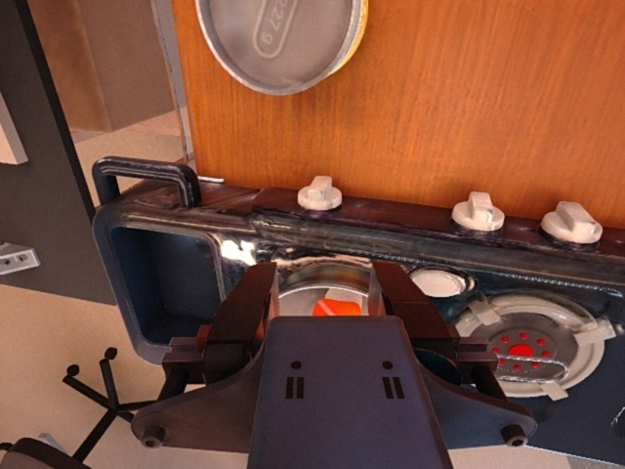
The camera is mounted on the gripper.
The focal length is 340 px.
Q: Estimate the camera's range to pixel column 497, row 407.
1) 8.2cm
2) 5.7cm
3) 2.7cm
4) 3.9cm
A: 1
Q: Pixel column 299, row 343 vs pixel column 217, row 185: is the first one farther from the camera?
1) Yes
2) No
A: 2
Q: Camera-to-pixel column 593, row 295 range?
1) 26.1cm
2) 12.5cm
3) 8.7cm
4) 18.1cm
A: 4
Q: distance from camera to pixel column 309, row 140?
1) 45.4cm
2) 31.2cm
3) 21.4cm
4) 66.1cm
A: 3
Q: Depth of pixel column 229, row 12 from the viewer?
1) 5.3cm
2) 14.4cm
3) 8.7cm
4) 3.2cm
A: 2
